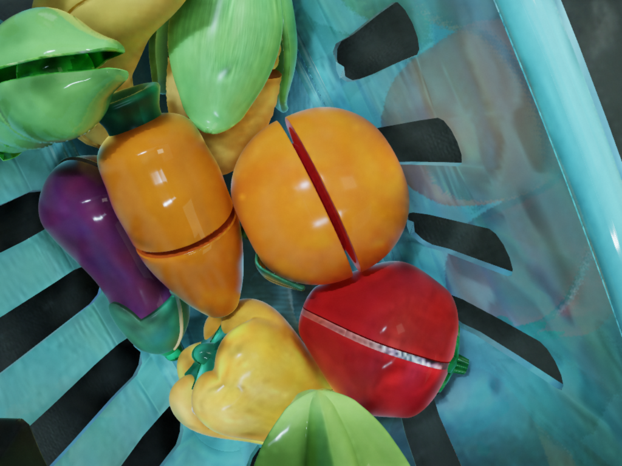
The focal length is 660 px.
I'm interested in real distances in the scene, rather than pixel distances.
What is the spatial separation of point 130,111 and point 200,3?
0.038 m

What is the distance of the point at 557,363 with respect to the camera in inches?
6.65

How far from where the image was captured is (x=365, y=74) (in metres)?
0.242

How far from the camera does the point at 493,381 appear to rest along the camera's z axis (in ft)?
0.729

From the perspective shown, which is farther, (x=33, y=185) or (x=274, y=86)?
(x=33, y=185)

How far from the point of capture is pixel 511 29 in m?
0.113

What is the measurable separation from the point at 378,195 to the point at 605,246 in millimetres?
84

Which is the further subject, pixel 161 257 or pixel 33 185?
pixel 33 185

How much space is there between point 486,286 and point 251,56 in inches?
3.89

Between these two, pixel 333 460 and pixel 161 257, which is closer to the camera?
pixel 333 460

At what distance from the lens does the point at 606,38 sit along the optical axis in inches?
9.40

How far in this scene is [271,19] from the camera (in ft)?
0.651

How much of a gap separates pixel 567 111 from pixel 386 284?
0.108 meters

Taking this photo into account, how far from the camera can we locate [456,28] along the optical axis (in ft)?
0.441

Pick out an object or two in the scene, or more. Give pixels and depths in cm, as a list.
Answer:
- orange carrot [161,167]: 18.8 cm
- green vegetable [44,37]: 15.8 cm
- red food [381,303]: 20.8 cm
- orange food [356,192]: 19.2 cm

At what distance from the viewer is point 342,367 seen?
8.35 inches

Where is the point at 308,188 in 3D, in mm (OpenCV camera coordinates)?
(-1, -13, 191)

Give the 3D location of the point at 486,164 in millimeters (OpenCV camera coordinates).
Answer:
(41, -16, 155)
